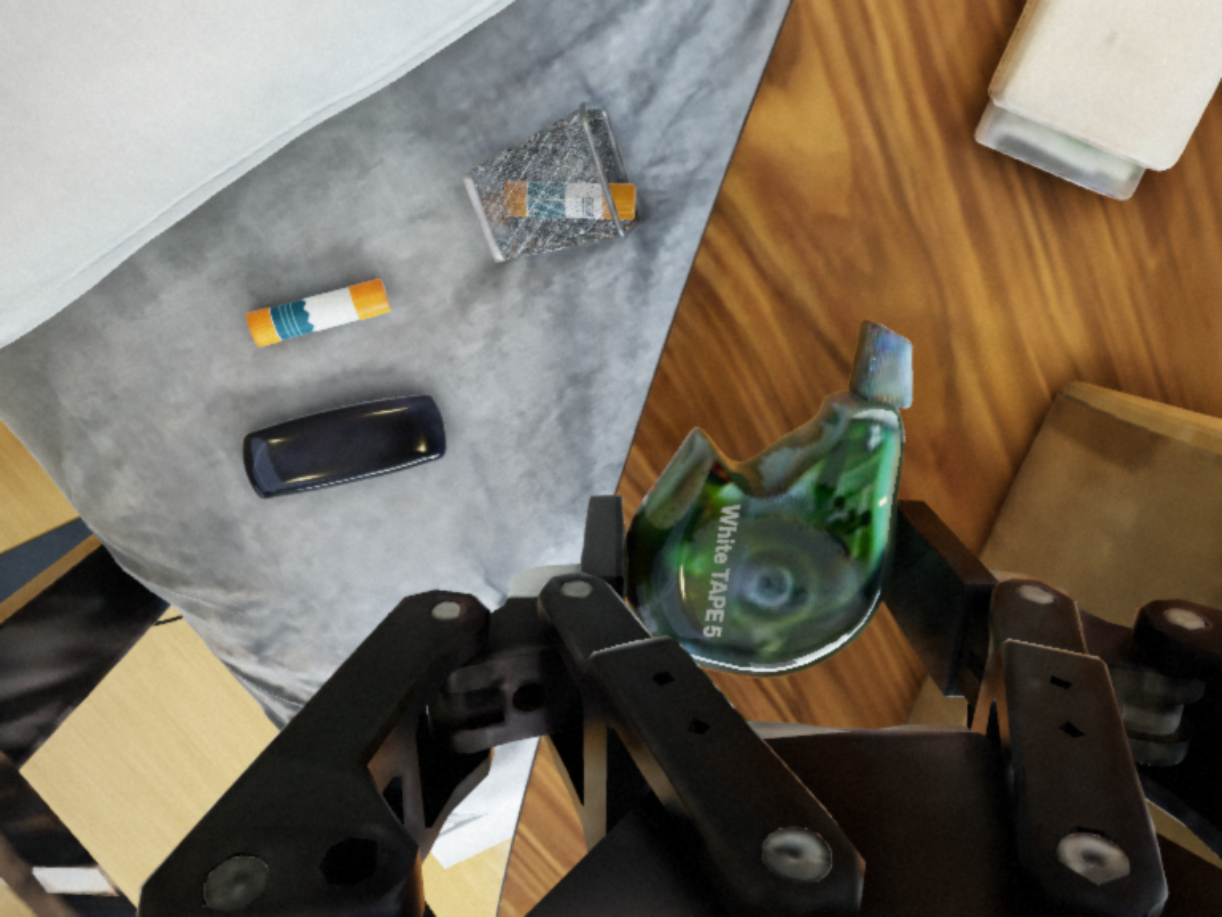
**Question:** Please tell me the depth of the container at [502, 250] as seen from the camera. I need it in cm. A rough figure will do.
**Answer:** Approximately 63 centimeters

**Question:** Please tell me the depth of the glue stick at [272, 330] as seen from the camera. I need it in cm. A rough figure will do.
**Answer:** Approximately 61 centimeters

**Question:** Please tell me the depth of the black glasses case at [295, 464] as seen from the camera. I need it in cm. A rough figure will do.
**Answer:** Approximately 64 centimeters

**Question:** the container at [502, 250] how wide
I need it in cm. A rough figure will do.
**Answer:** Approximately 9 centimeters

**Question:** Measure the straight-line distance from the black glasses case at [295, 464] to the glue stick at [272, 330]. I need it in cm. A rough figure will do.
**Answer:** Approximately 11 centimeters

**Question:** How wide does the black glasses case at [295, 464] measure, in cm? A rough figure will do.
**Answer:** Approximately 6 centimeters

